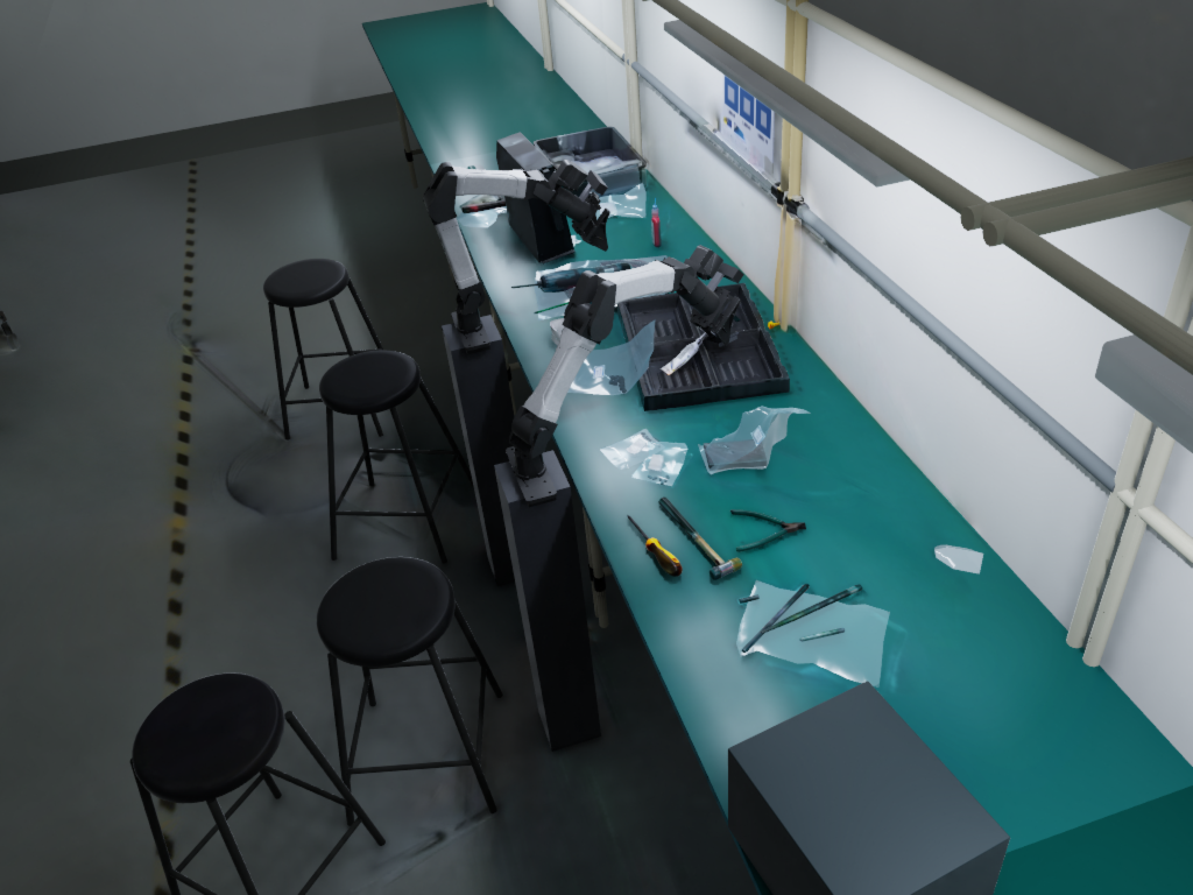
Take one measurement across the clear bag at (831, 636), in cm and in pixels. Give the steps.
Real size ≈ 25.4 cm
Endpoints: (743, 616), (882, 648)
Apparent size = √((882 − 743)² + (648 − 616)²) = 143 px
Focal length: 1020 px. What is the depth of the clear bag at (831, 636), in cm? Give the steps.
Depth = focal length × real size ÷ apparent size = 1020 × 25.4 ÷ 143 = 181.2 cm
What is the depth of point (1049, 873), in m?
1.469
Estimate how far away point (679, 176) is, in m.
3.240
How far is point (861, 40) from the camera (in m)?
1.954
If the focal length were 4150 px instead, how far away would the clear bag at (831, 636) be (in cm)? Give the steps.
Depth = focal length × real size ÷ apparent size = 4150 × 25.4 ÷ 143 = 737.1 cm
